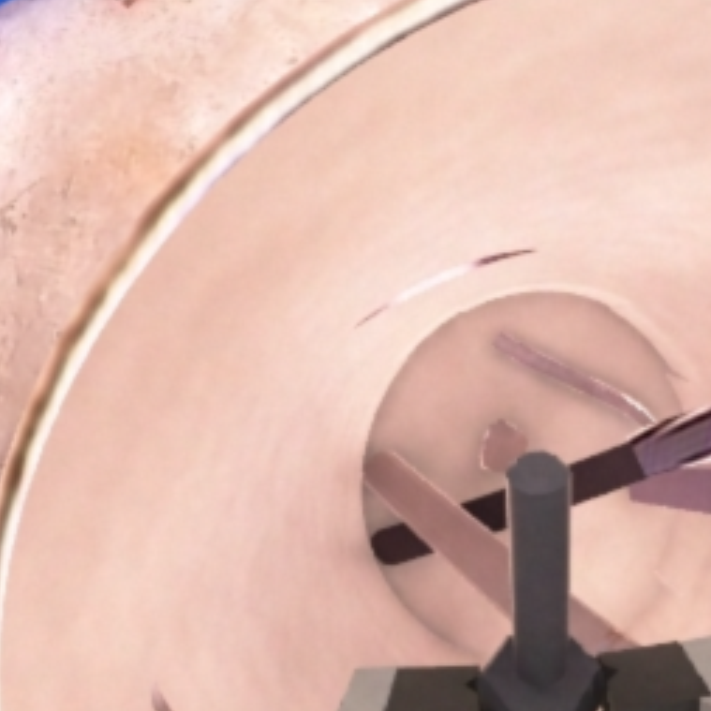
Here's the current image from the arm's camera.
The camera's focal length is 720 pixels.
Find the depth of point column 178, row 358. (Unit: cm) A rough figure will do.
15 cm
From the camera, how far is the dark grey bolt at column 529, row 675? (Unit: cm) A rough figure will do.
7 cm
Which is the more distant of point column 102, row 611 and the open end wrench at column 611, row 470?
the open end wrench at column 611, row 470
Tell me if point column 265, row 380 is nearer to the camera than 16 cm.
no
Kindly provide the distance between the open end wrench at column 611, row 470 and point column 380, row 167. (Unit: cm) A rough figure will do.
23 cm
